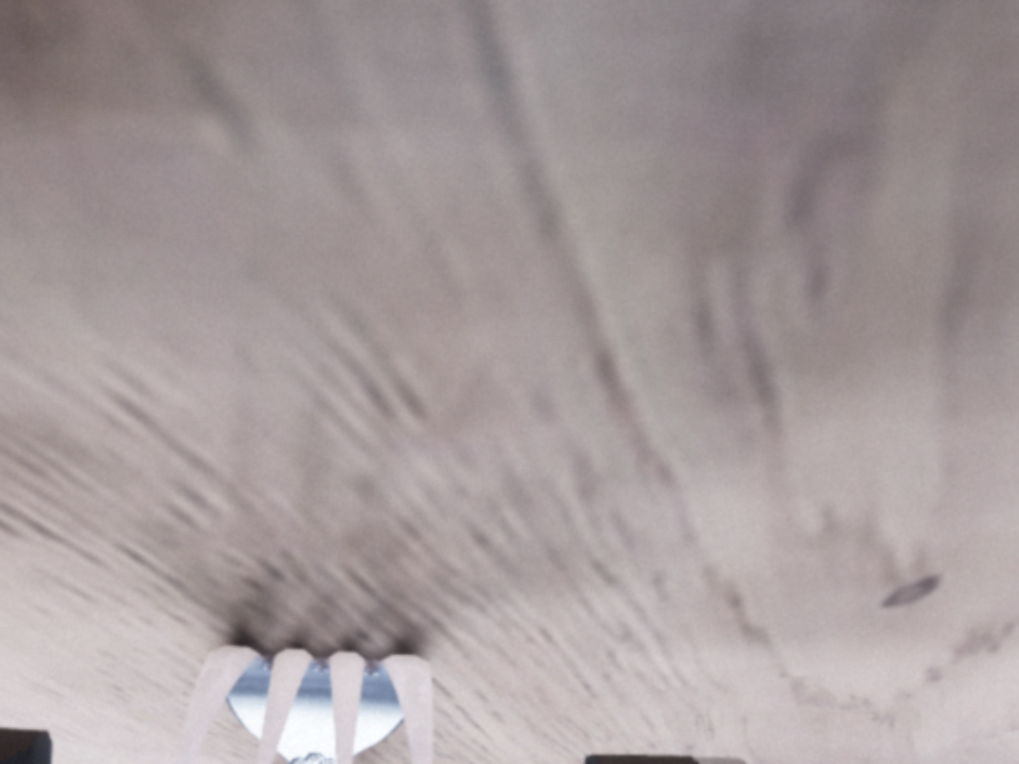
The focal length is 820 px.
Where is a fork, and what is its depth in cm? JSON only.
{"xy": [299, 691], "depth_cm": 10.7}
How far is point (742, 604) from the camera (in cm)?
9.1
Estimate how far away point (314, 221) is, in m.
0.052
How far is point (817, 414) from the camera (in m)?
0.065
